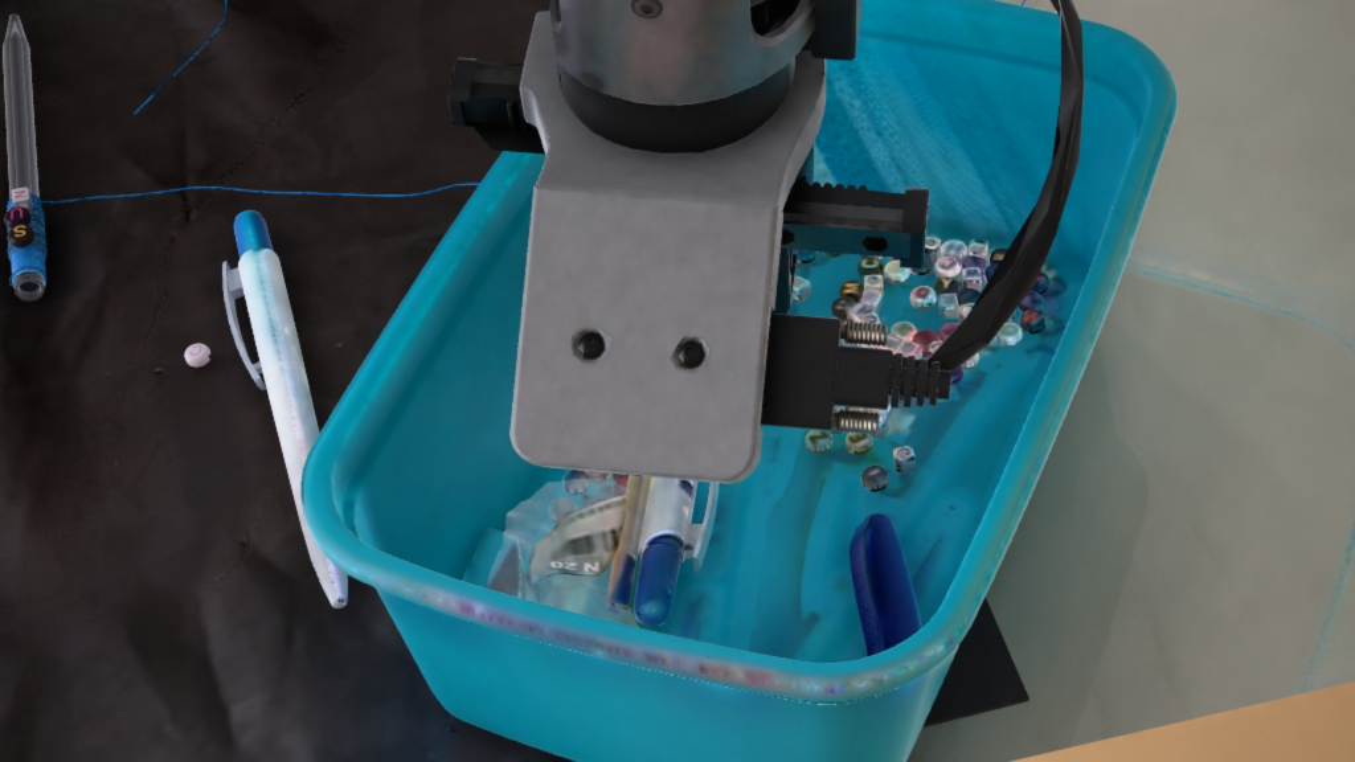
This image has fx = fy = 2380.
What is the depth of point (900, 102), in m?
0.61
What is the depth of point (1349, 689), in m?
0.35
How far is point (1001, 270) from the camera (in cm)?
47.5
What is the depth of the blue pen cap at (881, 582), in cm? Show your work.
Actual size ≈ 1.4 cm
Edge pixels: (853, 588), (910, 576)
Size in the image = sqrt((910 - 853)^2 + (588 - 576)^2) = 58 px
Depth = focal length * actual size / size in the image = 2380 * 1.4 / 58 = 57.4 cm
